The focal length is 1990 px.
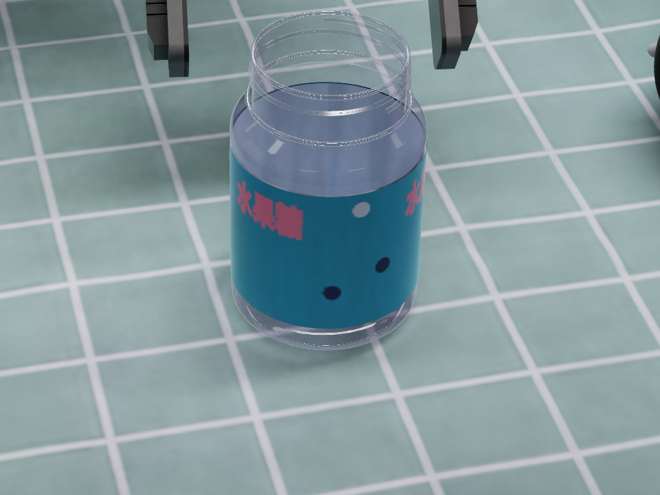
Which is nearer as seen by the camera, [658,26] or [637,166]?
[637,166]

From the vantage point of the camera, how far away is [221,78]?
803mm

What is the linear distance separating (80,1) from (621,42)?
230 millimetres

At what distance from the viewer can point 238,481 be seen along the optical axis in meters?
0.627

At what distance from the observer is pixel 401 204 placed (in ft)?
2.115

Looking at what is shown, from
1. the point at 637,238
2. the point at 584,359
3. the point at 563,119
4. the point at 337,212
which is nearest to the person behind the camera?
the point at 337,212

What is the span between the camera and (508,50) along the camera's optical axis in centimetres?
82.4

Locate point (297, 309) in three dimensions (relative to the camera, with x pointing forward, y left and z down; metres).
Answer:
(0.660, 0.011, 0.020)

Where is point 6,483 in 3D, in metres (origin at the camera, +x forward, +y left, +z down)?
(0.622, 0.102, 0.074)

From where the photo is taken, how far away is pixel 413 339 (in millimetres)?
681

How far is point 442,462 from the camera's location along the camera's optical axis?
63.6 centimetres

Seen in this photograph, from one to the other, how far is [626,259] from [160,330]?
0.559 feet

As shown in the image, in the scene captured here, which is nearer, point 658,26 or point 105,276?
point 105,276

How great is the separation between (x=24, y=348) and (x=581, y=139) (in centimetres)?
23.9

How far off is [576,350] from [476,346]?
0.111 feet

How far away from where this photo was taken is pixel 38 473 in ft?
2.055

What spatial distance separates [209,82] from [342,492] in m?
0.232

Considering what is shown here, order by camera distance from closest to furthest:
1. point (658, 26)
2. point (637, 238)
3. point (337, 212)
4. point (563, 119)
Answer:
1. point (337, 212)
2. point (637, 238)
3. point (563, 119)
4. point (658, 26)

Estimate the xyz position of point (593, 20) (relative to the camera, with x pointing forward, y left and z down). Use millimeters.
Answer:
(845, -112, -96)

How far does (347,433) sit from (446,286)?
0.082 metres

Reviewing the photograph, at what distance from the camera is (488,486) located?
2.061 feet

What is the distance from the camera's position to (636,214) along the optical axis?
73.9 cm

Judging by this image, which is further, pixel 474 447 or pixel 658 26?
pixel 658 26
